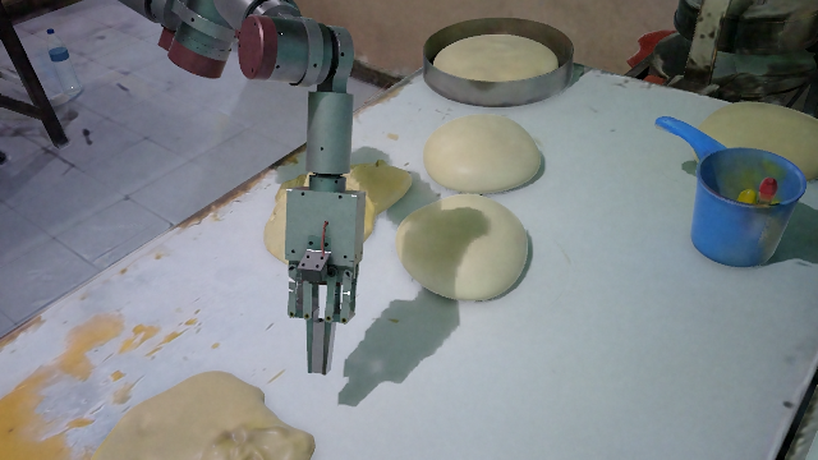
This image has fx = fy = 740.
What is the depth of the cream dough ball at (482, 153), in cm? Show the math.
Actual span ≈ 19.9 cm
Endpoints: (423, 153), (539, 153)
Span in the image = 539 - 423 = 116 px
Depth = focal length · actual span / span in the image = 740 · 19.9 / 116 = 126.9 cm
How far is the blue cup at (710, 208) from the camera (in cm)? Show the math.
Actual span ≈ 15.9 cm
Endpoints: (696, 250), (732, 148)
Span in the image = √((732 - 696)² + (250 - 148)²) = 108 px
Depth = focal length · actual span / span in the image = 740 · 15.9 / 108 = 108.9 cm
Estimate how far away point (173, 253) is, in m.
1.16
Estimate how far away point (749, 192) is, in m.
1.09
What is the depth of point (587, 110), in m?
1.44
